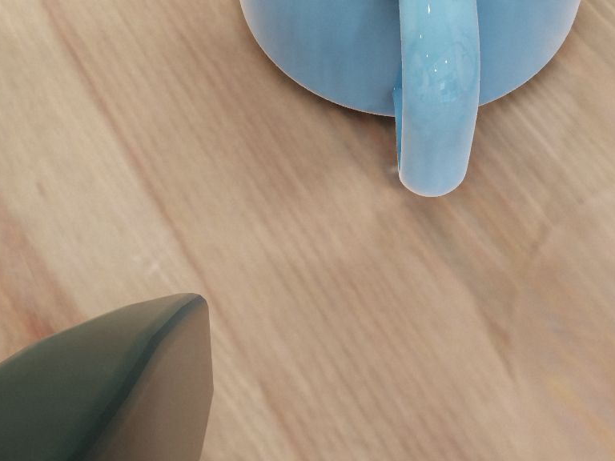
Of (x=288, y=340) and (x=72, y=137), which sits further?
(x=72, y=137)

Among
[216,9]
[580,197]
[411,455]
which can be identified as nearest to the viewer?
[411,455]

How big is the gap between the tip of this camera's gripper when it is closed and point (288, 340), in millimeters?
87

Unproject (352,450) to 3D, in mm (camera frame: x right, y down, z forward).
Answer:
(8, 41, 163)

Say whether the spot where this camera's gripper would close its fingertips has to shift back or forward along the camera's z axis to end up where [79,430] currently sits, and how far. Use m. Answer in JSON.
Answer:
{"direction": "back", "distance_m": 0.032}

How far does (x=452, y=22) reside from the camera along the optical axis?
132mm

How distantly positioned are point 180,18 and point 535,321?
0.110m

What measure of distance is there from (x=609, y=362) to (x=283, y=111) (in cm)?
8.8

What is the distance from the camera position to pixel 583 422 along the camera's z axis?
163 millimetres

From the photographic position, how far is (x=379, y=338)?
173 millimetres

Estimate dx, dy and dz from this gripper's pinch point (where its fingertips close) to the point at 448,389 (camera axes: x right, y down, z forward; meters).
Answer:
(0.015, 0.015, 0.079)

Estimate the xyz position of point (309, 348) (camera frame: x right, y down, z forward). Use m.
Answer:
(0.000, 0.023, 0.172)

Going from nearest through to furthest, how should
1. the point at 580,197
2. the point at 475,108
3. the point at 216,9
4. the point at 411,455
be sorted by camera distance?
the point at 475,108 → the point at 411,455 → the point at 580,197 → the point at 216,9

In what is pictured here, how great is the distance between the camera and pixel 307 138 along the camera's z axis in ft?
0.638

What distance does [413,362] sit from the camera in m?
0.170

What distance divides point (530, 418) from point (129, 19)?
0.428 ft

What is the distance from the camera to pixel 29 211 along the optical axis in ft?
0.622

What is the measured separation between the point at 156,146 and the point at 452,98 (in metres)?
0.083

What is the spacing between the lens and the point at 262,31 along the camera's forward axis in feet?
0.630

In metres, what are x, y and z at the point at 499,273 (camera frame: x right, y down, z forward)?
(0.039, 0.009, 0.178)

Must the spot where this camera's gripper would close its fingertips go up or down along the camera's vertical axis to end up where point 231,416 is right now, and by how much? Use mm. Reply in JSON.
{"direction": "down", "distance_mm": 20}

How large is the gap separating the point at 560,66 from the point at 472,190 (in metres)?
0.040

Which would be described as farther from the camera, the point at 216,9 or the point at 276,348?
the point at 216,9

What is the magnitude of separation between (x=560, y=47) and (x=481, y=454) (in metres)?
0.098

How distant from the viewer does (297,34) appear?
0.179 m

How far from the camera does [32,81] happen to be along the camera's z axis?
0.674 ft
